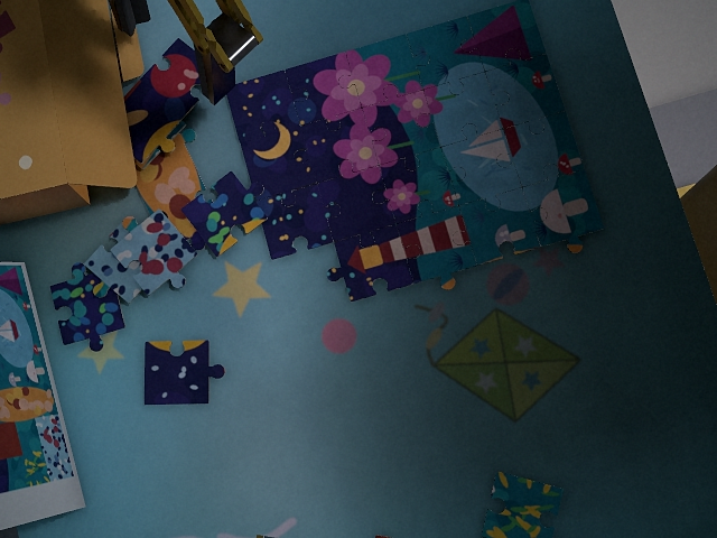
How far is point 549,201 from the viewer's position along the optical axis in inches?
27.98

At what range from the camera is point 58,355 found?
2.362 feet

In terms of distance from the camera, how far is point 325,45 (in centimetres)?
74.3

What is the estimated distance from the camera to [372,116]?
72.9cm

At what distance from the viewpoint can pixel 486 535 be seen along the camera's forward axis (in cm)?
67.8

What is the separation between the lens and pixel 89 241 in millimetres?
732

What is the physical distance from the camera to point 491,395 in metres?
0.695

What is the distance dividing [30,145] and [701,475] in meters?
0.501

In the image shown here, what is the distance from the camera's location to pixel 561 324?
0.700 metres

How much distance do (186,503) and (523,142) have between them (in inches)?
13.56

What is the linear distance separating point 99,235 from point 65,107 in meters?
0.096

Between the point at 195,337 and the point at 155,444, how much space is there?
0.258 feet

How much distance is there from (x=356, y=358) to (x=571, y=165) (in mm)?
203

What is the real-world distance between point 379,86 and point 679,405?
305 mm

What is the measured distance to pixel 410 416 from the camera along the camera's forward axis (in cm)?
69.7

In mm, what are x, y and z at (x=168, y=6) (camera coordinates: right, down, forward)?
(-141, -196, 756)

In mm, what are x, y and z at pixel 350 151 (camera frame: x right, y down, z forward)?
(-6, -84, 726)

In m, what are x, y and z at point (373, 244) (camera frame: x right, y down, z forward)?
(0.011, -0.017, 0.714)
